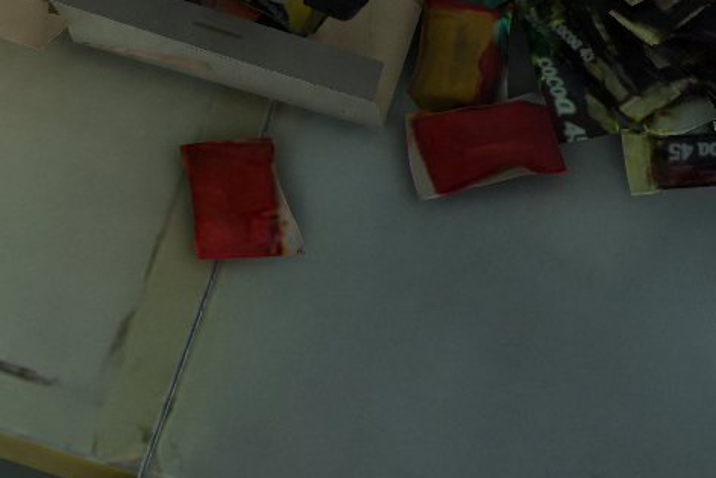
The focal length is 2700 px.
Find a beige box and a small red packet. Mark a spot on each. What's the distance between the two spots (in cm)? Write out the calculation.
Beige box: at (260, 64), depth ≈ 99.8 cm
Small red packet: at (436, 146), depth ≈ 106.4 cm
Difference across the image ≈ 7.7 cm
Depth difference = 106.4 - 99.8 = 6.6 cm
Straight-line distance = √(difference across the image² + depth difference²) = √(7.7² + 6.6²) = 10.1 cm
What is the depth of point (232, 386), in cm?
101.9
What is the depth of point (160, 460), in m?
1.004
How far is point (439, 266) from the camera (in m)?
1.045
